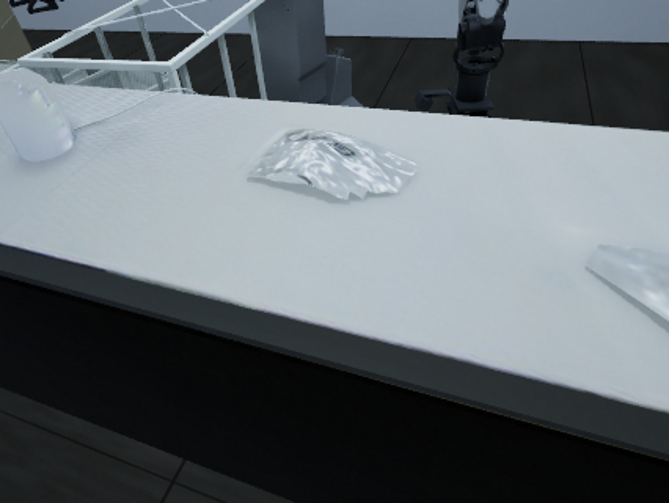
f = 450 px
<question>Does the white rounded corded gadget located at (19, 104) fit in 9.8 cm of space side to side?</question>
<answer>Yes</answer>
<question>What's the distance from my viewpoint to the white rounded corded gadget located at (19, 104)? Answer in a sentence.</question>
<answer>From the viewpoint of this photo, the white rounded corded gadget located at (19, 104) is 44.6 cm away.</answer>
